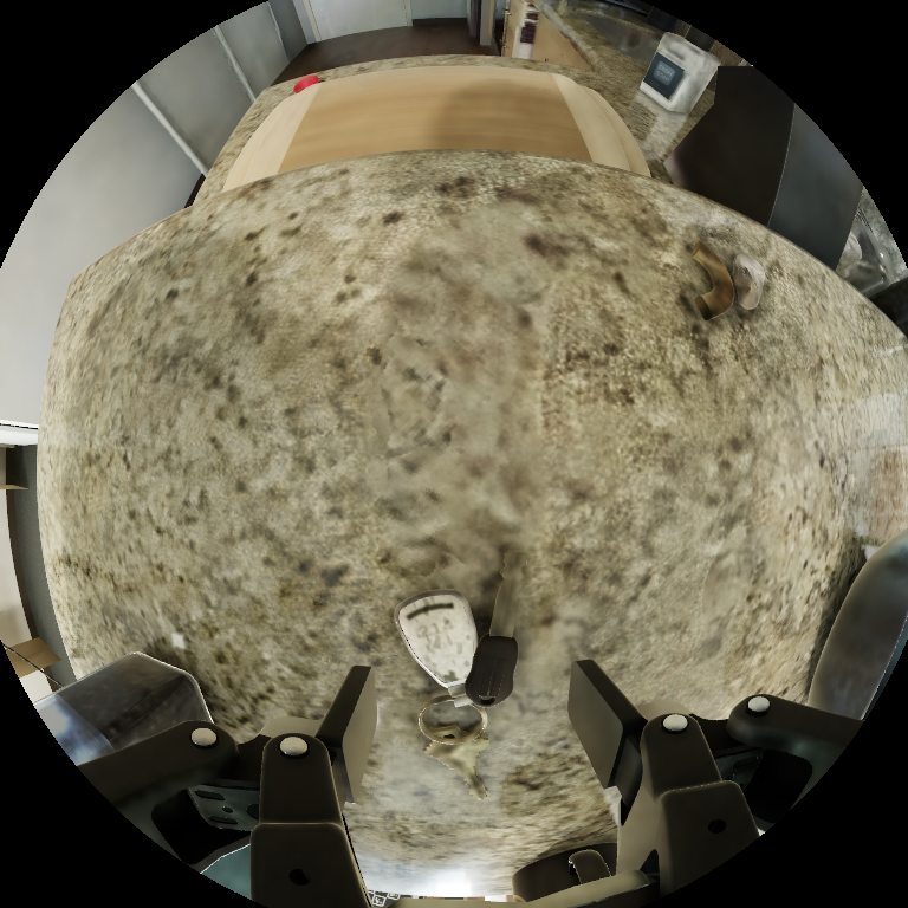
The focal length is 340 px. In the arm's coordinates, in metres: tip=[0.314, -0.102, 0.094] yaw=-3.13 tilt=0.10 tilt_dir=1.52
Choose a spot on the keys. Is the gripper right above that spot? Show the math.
Keys: at (425, 631)
Where the gripper would land: (473, 668)
Error right in the image ~ -0.016 m
Error up in the image ~ 0.013 m
Image right, in the arm's axes = (cos(yaw), sin(yaw)) = (cos(-3.13), sin(-3.13)) = (-1.000, -0.012)
Image up, in the arm's axes = (-sin(yaw), cos(yaw)) = (0.012, -1.000)
Move = error right * image right + error up * image up = -0.016 * (-1.000, -0.012) + 0.013 * (0.012, -1.000) = (0.016, -0.013) m
Goal = tip + move = (0.314, -0.102) + (0.016, -0.013) = (0.330, -0.115) m
Length of the move = sqrt(0.016**2 + (-0.013)**2) = 0.021 m
Lined up (within 0.02 m)? 0.021 >= 0.02, so no
